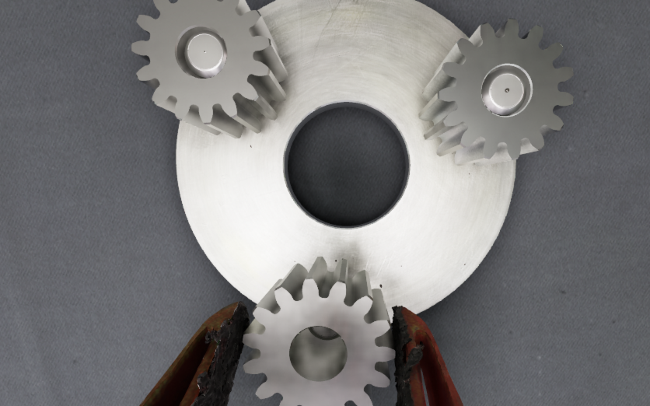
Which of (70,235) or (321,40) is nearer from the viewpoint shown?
(321,40)

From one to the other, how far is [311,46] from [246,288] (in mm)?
100

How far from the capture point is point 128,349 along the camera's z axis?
0.449ft

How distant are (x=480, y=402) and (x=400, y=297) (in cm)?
6.7

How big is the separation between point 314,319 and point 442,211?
0.069 m

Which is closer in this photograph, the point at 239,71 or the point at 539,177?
the point at 239,71

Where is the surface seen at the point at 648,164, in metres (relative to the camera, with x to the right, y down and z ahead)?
(0.140, -0.017, 0.114)

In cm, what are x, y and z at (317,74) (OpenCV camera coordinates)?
(-0.2, -5.0, 11.7)

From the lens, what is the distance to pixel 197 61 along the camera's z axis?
95mm

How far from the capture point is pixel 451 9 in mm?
120

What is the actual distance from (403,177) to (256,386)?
0.116 meters

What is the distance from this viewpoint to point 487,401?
12.4 cm

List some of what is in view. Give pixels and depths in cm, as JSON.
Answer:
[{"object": "steel planetary gear", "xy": [346, 373], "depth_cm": 7.6}]

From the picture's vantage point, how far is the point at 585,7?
11.5cm

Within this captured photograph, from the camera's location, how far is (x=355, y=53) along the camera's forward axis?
11.6 cm

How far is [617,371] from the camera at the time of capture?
0.118 metres

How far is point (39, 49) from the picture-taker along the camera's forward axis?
0.442 feet

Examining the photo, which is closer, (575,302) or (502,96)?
(502,96)
